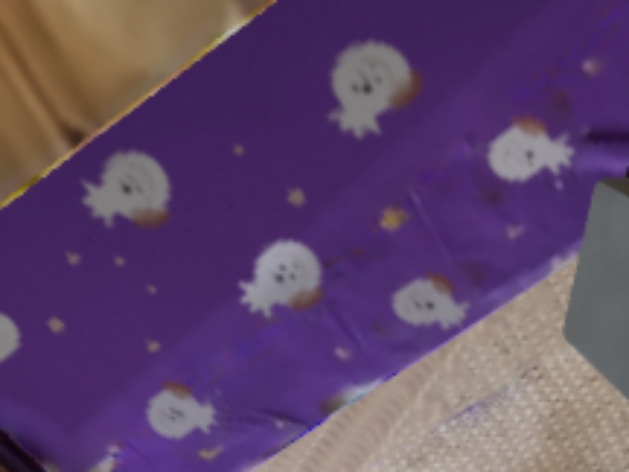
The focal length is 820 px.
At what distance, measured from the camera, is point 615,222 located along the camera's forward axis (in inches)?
3.39

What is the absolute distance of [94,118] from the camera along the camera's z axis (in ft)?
0.45

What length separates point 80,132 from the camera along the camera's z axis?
137mm

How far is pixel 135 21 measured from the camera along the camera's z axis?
0.435ft

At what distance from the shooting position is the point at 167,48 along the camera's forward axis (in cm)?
13.5
